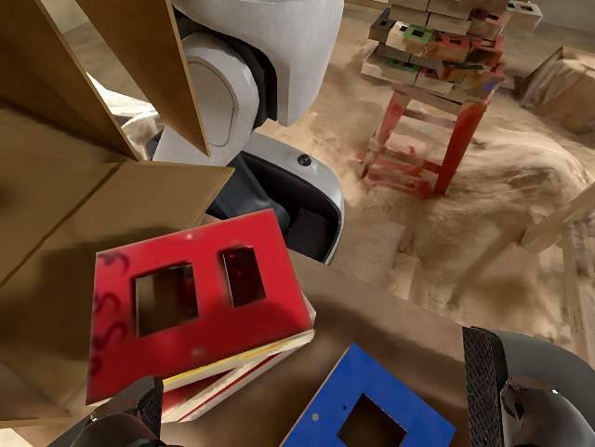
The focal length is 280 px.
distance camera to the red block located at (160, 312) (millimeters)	185
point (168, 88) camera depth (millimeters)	289
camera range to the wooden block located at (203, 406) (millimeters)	194
